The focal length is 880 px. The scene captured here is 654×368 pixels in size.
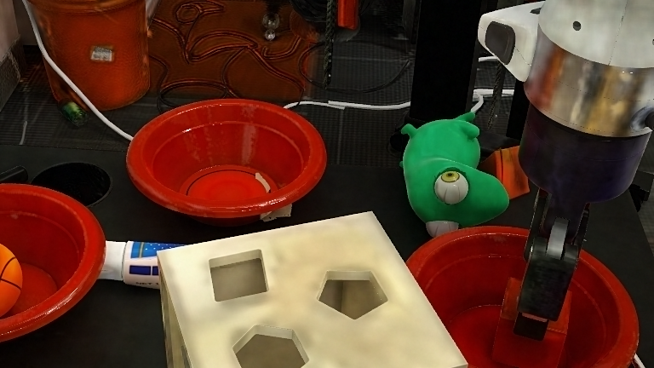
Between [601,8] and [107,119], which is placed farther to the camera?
[107,119]

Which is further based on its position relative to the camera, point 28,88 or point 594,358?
point 28,88

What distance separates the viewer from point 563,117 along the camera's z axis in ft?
1.662

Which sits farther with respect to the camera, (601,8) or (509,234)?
(509,234)

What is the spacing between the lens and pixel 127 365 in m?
0.643

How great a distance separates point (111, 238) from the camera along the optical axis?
75.5 centimetres

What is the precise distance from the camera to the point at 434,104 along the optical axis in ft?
3.612

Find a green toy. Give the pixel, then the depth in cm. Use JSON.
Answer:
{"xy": [454, 200], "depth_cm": 73.7}

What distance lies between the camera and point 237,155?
846 millimetres

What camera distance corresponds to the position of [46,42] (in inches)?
85.80

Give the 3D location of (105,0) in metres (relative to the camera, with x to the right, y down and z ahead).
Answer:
(-0.527, -0.436, 2.098)

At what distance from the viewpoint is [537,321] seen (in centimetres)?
60.3

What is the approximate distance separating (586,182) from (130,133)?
1.802m

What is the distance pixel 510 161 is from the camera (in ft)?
2.680

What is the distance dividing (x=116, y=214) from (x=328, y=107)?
1575 mm

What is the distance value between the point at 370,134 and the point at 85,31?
0.742m

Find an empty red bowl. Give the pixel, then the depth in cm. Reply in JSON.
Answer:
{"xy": [261, 138], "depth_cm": 83.9}

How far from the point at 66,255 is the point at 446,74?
0.546m

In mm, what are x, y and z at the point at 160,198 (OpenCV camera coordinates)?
(-136, 11, 721)
